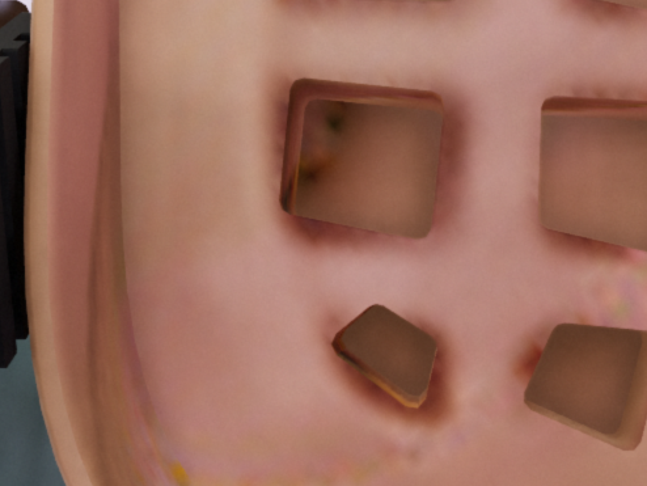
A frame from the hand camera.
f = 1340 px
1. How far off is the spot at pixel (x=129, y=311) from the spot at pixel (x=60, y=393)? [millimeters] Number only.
18
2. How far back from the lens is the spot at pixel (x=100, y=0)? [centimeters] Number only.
10.5
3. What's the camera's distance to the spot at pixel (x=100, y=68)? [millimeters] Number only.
105
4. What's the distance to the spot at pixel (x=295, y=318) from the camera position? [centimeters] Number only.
10.6
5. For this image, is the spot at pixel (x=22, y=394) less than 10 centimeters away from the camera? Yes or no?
No.
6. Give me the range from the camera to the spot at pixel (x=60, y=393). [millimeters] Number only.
90
